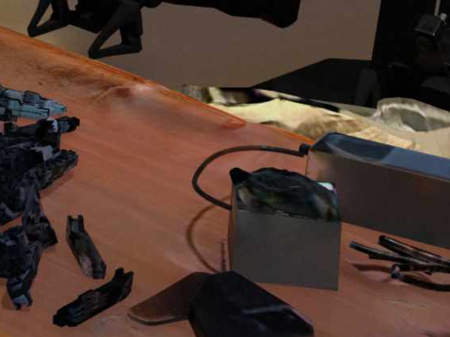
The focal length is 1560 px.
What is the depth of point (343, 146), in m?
1.215
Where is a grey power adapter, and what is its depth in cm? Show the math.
Pixel: (382, 203)
Edges: (381, 231), (400, 147)
Size in pixels = √((400 - 381)² + (231 - 147)²) = 86 px
Physical size ≈ 6.9 cm
Depth = focal length × physical size / size in pixels = 1560 × 6.9 / 86 = 125.2 cm
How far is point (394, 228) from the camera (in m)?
1.203
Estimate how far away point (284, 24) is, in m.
2.330
